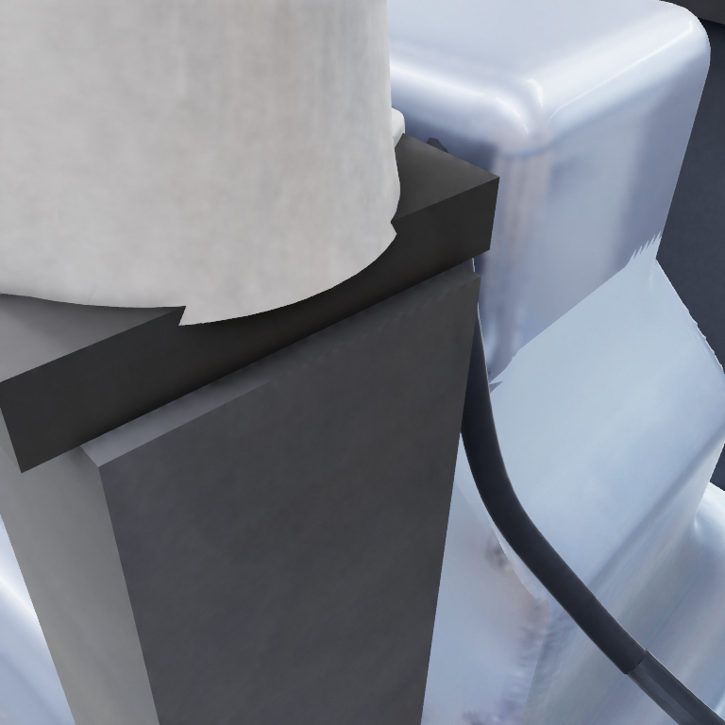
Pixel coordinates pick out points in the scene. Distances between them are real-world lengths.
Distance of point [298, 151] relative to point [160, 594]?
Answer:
around 13.4 cm
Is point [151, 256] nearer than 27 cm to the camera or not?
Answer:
yes
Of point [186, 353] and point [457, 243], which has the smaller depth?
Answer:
point [186, 353]
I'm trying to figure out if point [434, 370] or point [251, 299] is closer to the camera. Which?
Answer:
point [251, 299]
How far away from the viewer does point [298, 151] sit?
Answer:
around 20.8 cm
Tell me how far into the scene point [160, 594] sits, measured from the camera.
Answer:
around 24.4 cm
